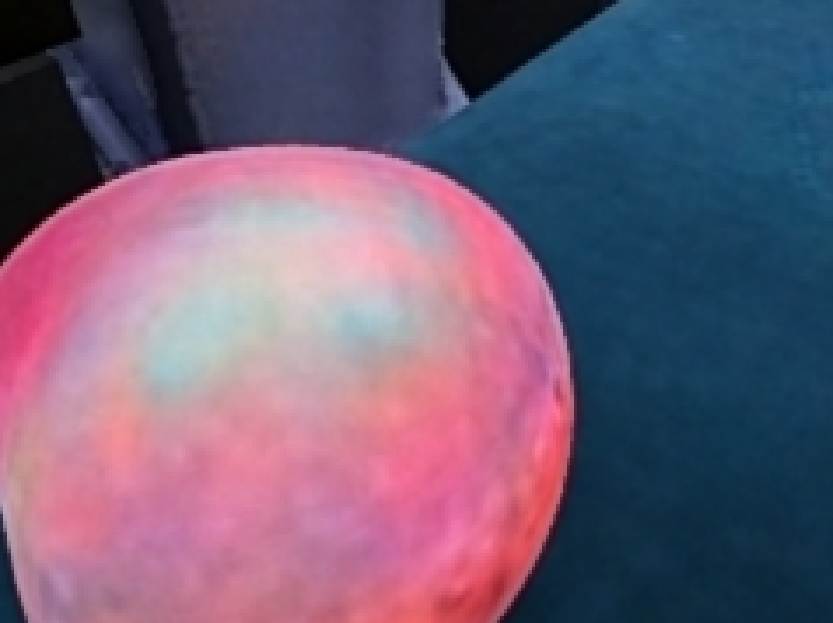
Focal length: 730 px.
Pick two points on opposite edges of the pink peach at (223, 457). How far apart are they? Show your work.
Real size: about 6.0 cm
Opposite edges: (4, 525), (566, 352)
Size in the image = sqrt((566 - 4)^2 + (525 - 352)^2) = 588 px
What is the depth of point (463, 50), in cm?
58.4
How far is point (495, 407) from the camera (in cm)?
7.2
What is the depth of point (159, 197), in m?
0.073
